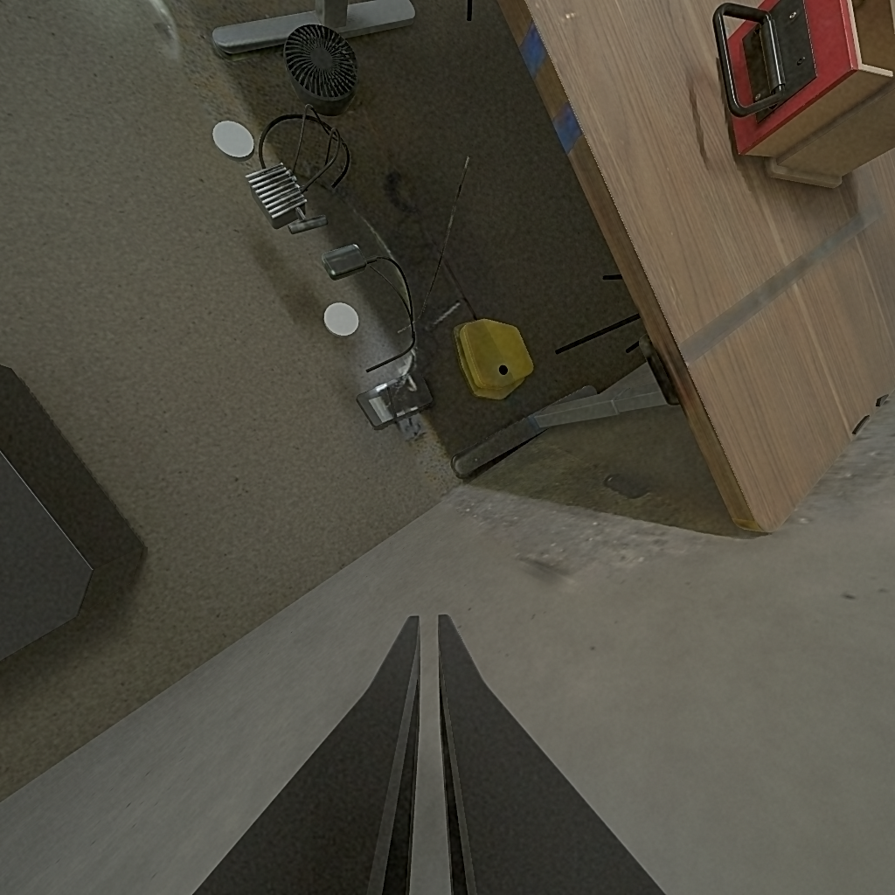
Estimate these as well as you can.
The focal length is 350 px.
- Grasp planning: width of the floor fan? [centimetres]
= 21.4
- Can I get the width of the yellow block? [centimetres]
= 23.6
- Is the wooden box or is the yellow block the farther one from the camera?
= yellow block
